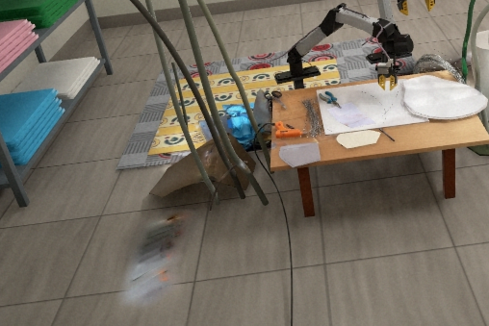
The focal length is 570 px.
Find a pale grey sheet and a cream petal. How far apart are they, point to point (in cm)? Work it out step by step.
Pale grey sheet: at (292, 152), depth ≈ 209.5 cm
Cream petal: at (347, 143), depth ≈ 210.9 cm
Gap across the image ≈ 20.4 cm
Depth gap = 210.9 - 209.5 = 1.4 cm
Distance = √(gap across the image² + depth gap²) = √(20.4² + 1.4²) = 20.4 cm
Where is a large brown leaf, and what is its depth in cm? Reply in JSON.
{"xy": [177, 176], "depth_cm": 245.7}
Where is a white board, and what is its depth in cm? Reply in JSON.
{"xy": [400, 117], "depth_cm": 223.3}
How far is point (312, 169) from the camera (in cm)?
251.4
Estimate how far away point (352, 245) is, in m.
2.056
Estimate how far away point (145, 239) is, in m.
2.219
